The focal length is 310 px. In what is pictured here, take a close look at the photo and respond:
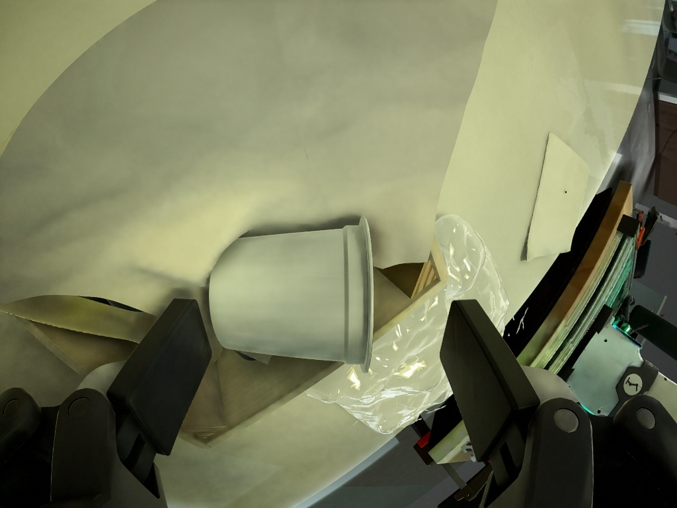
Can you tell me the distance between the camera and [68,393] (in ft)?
0.422

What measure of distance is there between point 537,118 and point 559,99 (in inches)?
1.85

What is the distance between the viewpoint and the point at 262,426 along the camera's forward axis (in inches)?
8.08

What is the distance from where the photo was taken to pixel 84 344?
7.8cm

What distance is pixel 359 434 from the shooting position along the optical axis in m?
0.264

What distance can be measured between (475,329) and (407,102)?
0.054 meters

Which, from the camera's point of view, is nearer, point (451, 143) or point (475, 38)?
point (475, 38)

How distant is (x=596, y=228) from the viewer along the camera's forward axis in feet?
1.334

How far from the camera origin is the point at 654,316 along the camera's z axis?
1.284ft

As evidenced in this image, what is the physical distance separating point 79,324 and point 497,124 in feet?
0.823

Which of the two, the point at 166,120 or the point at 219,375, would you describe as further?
the point at 219,375

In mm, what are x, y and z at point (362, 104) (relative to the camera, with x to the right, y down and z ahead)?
(5, -32, 60)

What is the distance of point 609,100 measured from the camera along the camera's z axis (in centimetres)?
24.1

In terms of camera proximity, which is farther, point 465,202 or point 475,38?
point 465,202

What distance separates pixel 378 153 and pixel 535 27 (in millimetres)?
226

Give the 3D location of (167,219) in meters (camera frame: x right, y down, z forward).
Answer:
(-0.045, -0.009, 0.071)

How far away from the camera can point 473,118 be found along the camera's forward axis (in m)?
0.170
